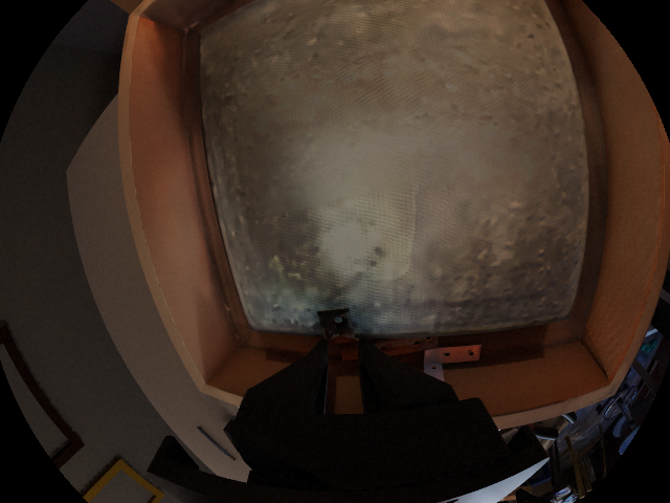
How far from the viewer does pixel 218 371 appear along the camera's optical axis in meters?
0.158

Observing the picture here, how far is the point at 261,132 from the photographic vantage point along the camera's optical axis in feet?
0.335

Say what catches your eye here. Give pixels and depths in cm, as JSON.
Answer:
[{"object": "small metal bracket", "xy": [432, 359], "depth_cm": 13.9}, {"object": "bent metal bracket", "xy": [345, 326], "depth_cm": 11.5}]

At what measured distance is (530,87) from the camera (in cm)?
6.3

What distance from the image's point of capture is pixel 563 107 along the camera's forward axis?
0.196 feet

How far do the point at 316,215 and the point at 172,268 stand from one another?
0.105 m

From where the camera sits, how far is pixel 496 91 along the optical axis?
6.9 centimetres

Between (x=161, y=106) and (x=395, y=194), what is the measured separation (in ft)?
0.542

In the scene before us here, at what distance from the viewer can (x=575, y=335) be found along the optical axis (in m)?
0.107

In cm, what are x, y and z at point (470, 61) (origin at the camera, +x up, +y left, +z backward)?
(7.9, -5.7, -6.8)

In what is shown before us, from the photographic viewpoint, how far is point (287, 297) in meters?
0.127

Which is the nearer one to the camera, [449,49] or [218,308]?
[449,49]

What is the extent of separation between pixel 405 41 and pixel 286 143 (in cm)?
7.1

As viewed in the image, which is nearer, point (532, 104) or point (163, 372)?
point (532, 104)

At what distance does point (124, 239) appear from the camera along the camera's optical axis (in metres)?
0.243

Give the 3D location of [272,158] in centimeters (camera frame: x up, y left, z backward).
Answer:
(4.3, 2.9, -10.5)

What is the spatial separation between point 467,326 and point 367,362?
0.176 ft
